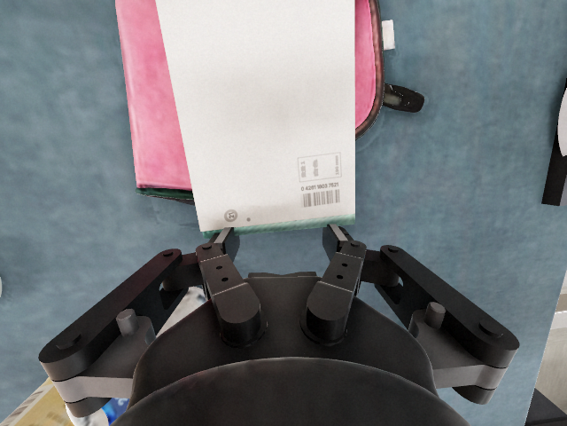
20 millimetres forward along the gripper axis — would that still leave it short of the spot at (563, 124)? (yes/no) Yes.
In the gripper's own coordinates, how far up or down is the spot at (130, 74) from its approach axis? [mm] 111 millimetres up.
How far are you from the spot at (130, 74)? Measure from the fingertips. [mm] Roughly 153 millimetres.
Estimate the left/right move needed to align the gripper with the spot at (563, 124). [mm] 241 millimetres to the right.
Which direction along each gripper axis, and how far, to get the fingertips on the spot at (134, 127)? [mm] 108 millimetres to the left, 78 millimetres up and 18 millimetres forward.
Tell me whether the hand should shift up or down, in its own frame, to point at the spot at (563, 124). Up.
